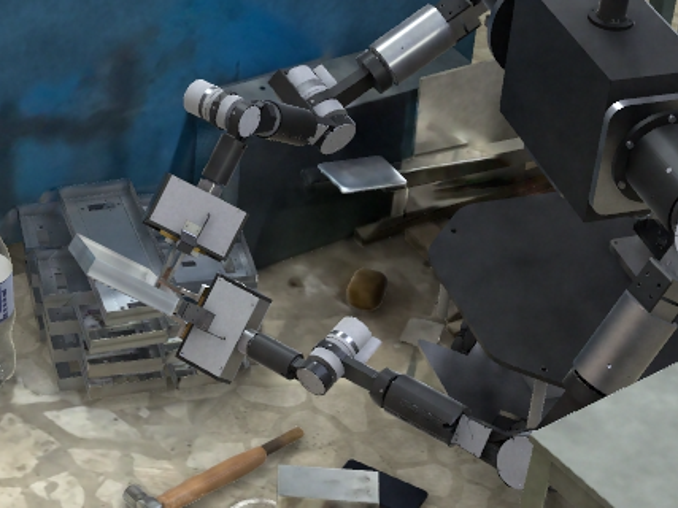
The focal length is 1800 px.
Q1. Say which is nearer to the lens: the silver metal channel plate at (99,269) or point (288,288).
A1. the silver metal channel plate at (99,269)

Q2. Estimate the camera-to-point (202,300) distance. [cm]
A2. 269 cm

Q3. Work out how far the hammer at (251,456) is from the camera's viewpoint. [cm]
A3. 305 cm

